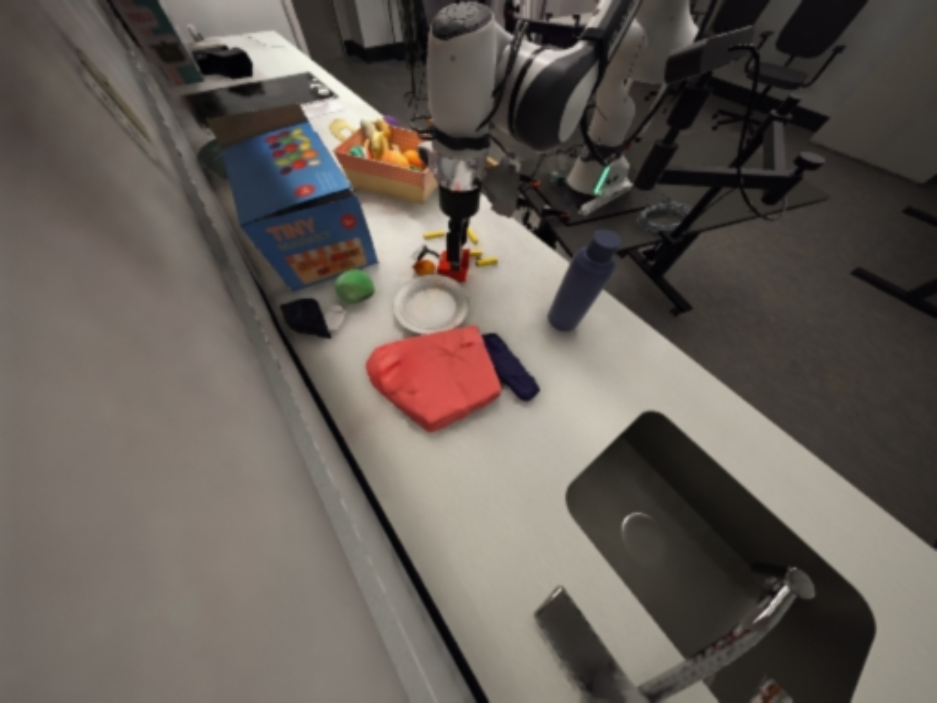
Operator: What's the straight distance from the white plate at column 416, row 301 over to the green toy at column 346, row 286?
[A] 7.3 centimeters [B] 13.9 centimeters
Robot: [B]
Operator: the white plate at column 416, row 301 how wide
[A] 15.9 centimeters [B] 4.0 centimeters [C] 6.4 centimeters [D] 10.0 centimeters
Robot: [A]
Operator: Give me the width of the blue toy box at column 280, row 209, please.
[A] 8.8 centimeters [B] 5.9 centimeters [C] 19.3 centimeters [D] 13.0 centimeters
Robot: [C]
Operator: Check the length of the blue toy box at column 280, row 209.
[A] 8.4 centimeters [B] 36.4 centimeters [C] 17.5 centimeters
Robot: [B]
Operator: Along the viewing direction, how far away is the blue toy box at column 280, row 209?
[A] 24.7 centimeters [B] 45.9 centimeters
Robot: [B]
